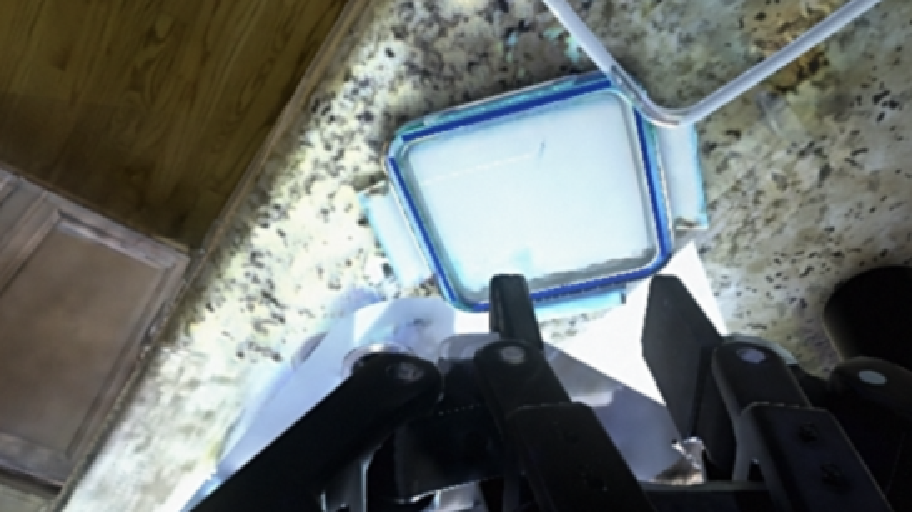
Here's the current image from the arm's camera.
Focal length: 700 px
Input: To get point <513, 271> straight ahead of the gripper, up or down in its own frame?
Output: down
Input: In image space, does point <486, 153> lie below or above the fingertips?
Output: above
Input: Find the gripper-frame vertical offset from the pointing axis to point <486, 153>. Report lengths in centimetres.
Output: down 3.4 centimeters
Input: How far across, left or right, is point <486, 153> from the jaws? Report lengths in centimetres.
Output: left 1.0 centimeters
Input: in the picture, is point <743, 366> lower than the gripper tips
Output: yes
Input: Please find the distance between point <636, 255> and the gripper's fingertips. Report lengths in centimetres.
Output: roughly 36.3 centimeters
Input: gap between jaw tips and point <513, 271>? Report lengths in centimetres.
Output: roughly 36.1 centimeters
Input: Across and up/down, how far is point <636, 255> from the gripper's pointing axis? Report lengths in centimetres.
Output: right 10.2 centimeters, down 11.6 centimeters
